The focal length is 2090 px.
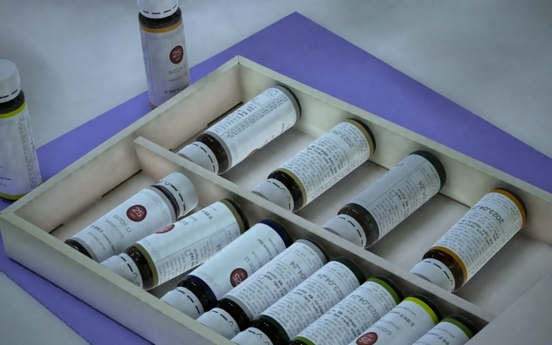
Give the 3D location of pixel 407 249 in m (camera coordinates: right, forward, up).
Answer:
(0.066, 1.050, -0.039)

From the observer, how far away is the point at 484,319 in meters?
0.97

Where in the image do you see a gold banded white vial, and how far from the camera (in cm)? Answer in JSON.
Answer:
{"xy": [301, 172], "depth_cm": 107.1}

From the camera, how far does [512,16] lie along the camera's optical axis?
47.96 inches

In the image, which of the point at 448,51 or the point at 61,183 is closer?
the point at 61,183

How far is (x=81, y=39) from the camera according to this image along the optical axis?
123.8 centimetres

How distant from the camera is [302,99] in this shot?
3.700ft

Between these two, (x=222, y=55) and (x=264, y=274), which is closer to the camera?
(x=264, y=274)

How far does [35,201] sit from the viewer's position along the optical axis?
3.503ft

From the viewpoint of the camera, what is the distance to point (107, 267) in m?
1.02

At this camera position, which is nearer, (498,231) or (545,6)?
(498,231)

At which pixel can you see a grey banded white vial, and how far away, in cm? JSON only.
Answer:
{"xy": [277, 104], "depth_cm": 112.3}

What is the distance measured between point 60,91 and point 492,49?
24.8 centimetres

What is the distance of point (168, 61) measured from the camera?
1.14 meters

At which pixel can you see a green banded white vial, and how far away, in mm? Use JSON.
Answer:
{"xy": [392, 195], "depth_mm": 1050}

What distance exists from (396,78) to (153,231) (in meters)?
0.19

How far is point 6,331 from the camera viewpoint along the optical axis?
3.378ft

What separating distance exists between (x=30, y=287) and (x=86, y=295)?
3.6 centimetres

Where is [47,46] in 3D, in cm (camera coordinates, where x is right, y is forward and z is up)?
(-13.5, 123.4, 7.4)

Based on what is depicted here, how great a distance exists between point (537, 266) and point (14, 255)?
0.867ft
